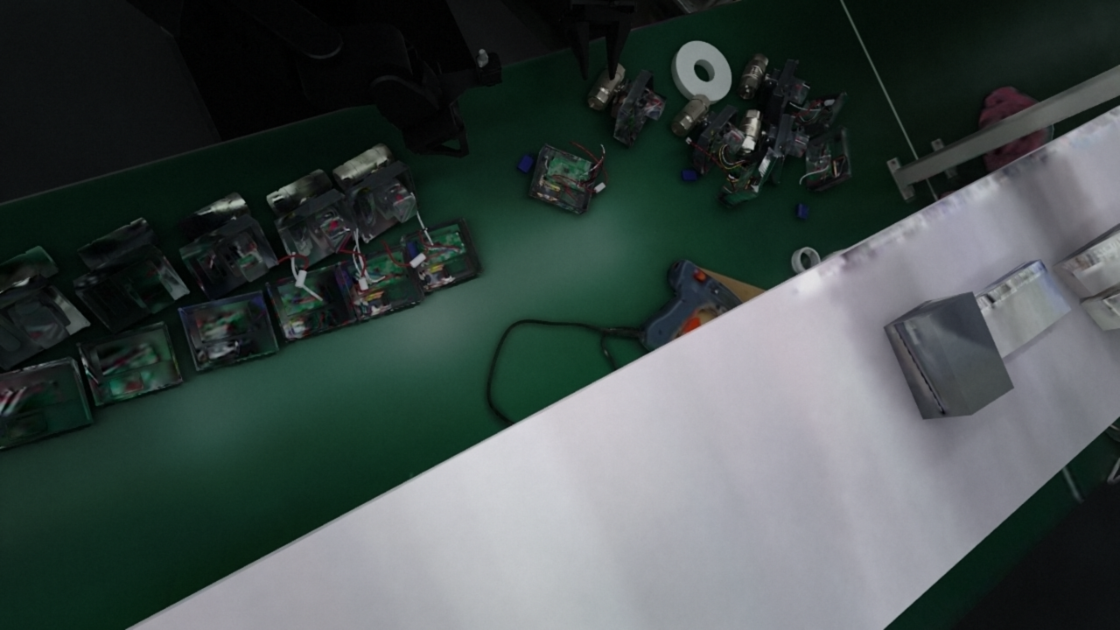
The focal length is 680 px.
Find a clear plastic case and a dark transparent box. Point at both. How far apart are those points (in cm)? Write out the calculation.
Clear plastic case: pixel (299, 318), depth ≈ 87.2 cm
Dark transparent box: pixel (120, 255), depth ≈ 77.5 cm
Offset in the image plane ≈ 18.3 cm
Depth offset = 87.2 − 77.5 = 9.7 cm
Straight-line distance = √(offset in the image plane² + depth offset²) = √(18.3² + 9.7²) = 20.7 cm
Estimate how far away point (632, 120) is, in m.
1.065
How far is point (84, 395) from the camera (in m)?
0.767
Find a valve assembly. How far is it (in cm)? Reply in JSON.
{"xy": [781, 89], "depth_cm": 115.7}
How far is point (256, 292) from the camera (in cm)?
83.6
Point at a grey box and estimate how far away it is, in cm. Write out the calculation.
Position in the image: (930, 350)
Edges: (924, 302), (973, 413)
Apparent span = √((973 − 924)² + (413 − 302)²) = 121 px
True span ≈ 10.8 cm
Depth = focal length × true span / apparent span = 680 × 10.8 / 121 = 60.7 cm
